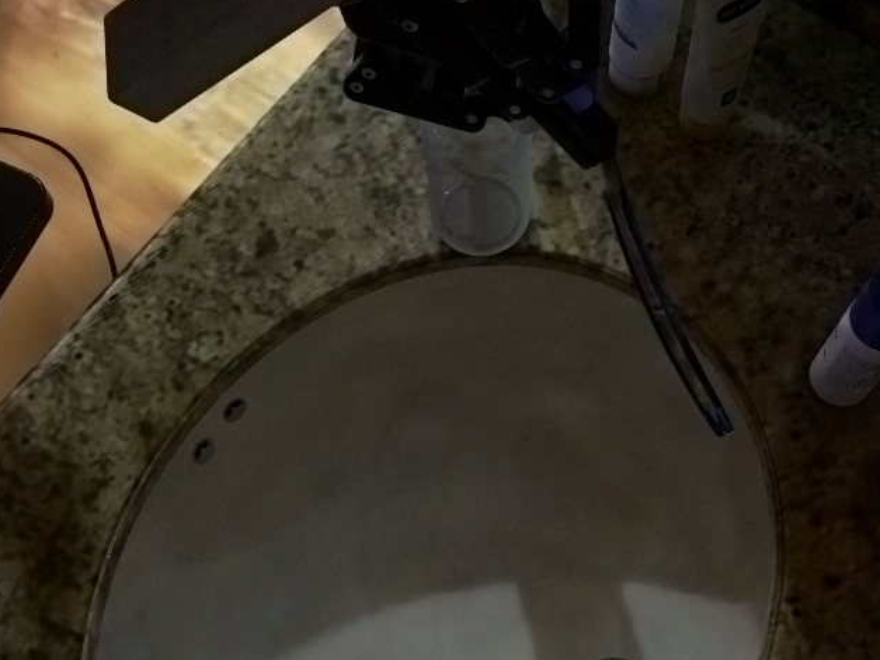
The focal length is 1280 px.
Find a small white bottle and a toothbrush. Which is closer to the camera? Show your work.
Small white bottle: at (842, 351), depth: about 67.9 cm
Toothbrush: at (616, 201), depth: about 53.3 cm
Compare the depths: 53.3 < 67.9
Answer: toothbrush
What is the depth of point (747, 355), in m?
0.745
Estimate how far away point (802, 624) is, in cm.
69.0
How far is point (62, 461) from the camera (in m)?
0.730
